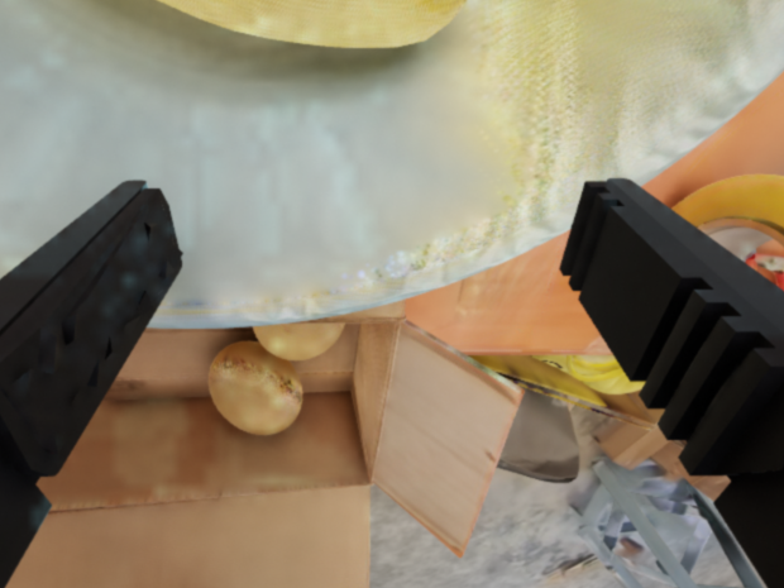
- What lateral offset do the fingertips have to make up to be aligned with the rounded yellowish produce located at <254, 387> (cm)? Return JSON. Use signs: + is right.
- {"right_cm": -6.0}
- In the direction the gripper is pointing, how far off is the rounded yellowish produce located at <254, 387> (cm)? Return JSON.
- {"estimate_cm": 9.3}
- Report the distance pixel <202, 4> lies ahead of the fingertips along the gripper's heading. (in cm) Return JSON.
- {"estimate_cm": 9.9}
